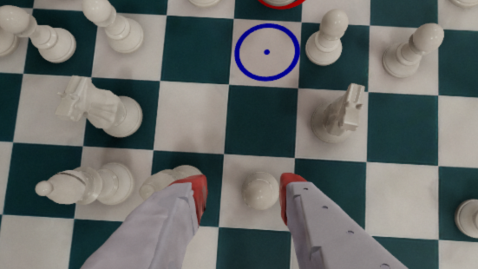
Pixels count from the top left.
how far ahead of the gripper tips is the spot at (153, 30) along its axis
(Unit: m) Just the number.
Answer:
0.08
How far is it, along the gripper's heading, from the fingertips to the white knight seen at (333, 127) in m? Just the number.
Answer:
0.04
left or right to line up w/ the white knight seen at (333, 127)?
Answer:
right
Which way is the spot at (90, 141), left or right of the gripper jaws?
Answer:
left
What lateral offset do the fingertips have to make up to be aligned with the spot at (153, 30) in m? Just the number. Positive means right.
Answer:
-0.06
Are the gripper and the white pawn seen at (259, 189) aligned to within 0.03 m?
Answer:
Yes
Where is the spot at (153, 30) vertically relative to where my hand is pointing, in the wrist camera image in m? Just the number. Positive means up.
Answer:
+0.05
